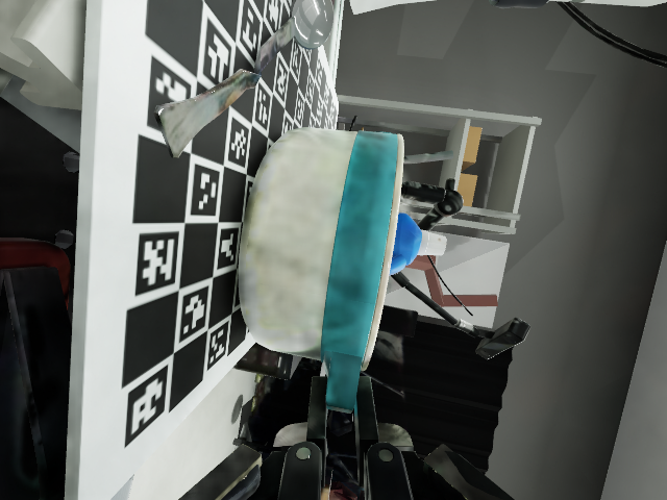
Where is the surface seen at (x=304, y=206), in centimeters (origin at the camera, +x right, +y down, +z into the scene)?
(-1.1, -1.6, 11.4)

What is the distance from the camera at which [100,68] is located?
56 mm

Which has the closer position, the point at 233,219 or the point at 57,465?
the point at 57,465

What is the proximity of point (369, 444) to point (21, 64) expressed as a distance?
0.440 feet

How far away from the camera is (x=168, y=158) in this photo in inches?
3.07

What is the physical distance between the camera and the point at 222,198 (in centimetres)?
10.9

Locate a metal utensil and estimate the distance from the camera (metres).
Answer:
[313,23], 0.160 metres

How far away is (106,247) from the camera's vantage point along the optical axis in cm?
6.3

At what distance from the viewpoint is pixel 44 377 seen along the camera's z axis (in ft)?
0.257

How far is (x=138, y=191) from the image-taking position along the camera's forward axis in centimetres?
7.0

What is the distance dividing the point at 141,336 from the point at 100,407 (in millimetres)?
17

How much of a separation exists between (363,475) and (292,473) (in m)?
0.034

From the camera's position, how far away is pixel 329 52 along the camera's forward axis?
286 mm

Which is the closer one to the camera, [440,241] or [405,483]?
[405,483]

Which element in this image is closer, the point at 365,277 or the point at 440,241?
the point at 365,277

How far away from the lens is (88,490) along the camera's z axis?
68 millimetres

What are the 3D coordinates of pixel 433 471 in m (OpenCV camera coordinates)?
(0.030, 0.067, 0.092)

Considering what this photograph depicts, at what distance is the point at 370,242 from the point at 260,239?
41 mm

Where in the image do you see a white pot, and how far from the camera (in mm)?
(324, 189), 115 mm
